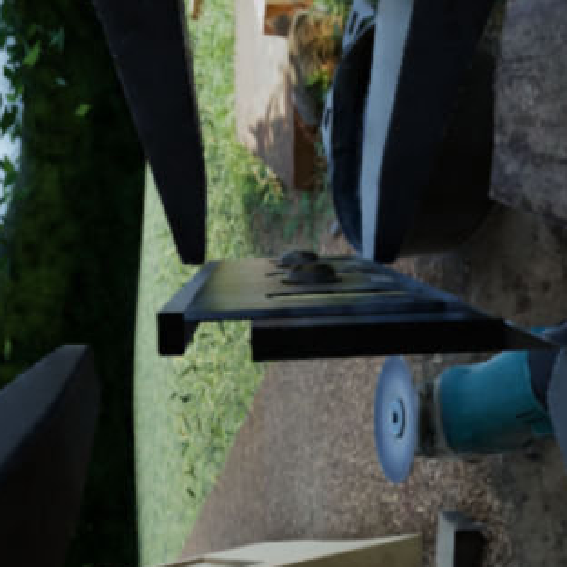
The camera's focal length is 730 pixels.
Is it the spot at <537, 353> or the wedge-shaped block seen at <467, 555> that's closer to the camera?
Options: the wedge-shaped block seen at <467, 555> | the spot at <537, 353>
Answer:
the spot at <537, 353>
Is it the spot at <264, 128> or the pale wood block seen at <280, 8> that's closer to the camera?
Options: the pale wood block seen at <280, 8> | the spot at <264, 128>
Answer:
the pale wood block seen at <280, 8>
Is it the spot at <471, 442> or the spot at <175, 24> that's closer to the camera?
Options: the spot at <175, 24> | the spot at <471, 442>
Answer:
the spot at <175, 24>
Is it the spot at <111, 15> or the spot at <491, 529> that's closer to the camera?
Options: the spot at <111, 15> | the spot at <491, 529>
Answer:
the spot at <111, 15>
